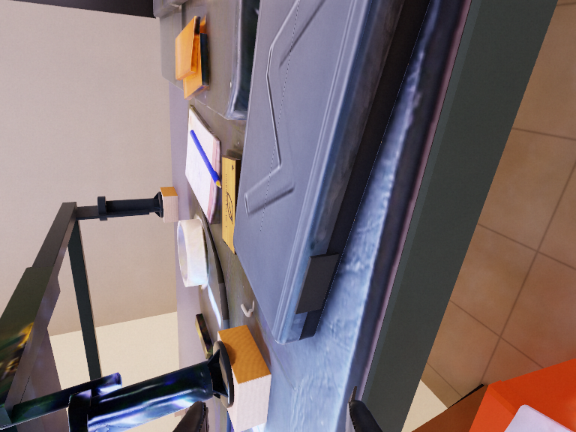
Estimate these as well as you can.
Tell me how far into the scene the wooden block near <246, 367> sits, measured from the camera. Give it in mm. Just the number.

255

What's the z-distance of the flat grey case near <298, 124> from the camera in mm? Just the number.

134

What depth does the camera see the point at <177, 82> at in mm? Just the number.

359

